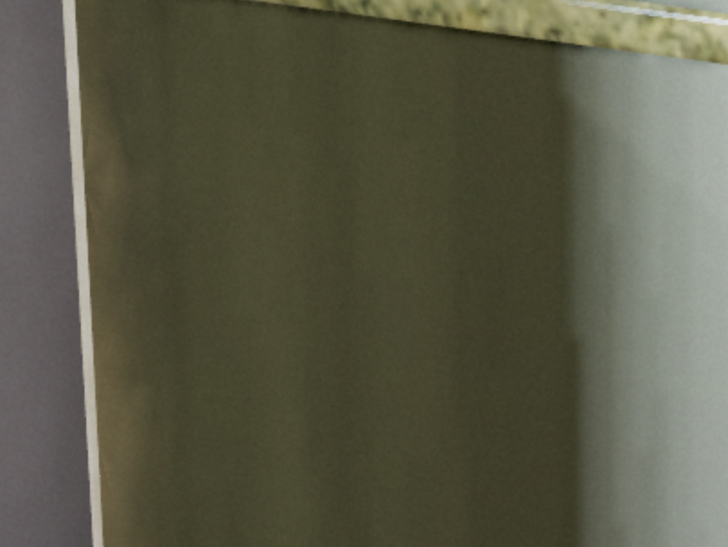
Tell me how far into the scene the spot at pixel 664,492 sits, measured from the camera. 9.5 feet
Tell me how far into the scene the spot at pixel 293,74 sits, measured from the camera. 9.8 feet
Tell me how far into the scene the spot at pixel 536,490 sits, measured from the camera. 9.7 feet
